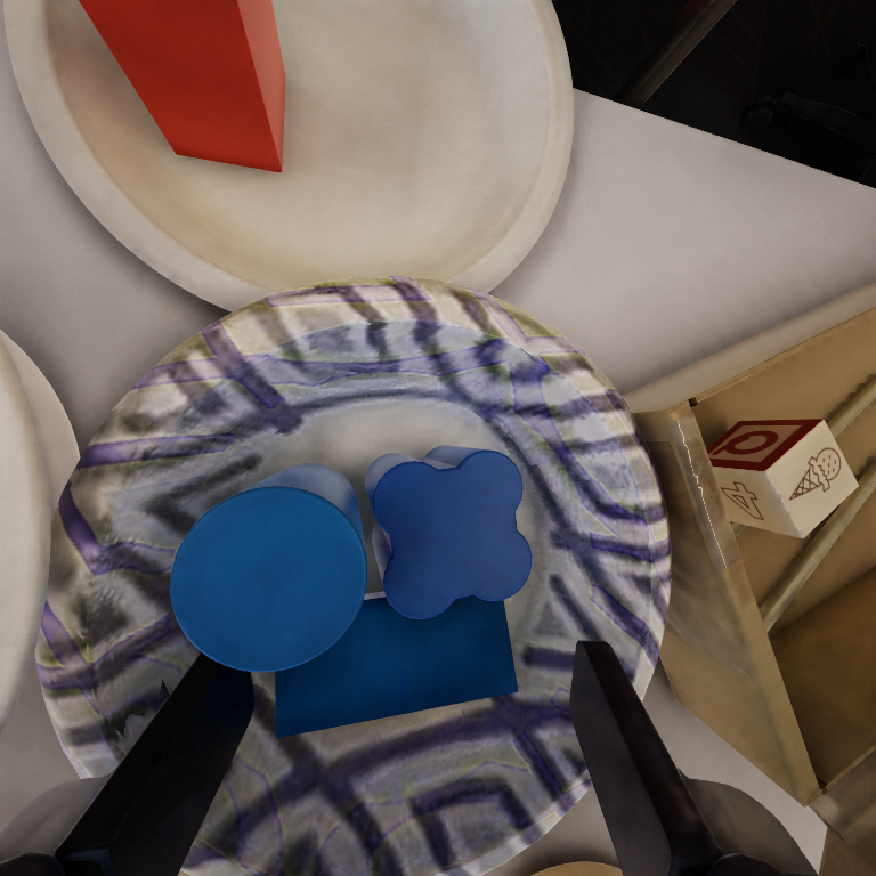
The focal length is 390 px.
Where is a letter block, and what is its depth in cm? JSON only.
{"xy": [769, 461], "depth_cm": 12.2}
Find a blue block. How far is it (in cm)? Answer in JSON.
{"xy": [282, 599], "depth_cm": 6.2}
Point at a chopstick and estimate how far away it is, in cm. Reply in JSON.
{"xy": [851, 411], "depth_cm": 16.4}
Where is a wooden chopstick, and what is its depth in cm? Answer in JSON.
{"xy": [820, 549], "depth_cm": 16.1}
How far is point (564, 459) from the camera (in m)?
0.121
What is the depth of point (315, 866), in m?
0.089
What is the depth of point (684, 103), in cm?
104.3
